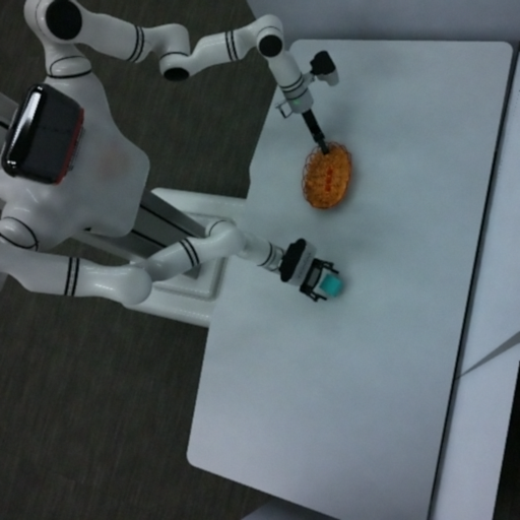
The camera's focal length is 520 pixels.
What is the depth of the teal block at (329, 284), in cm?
130.0
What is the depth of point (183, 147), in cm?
242.2
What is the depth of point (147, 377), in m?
2.21
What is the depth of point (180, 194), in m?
2.01
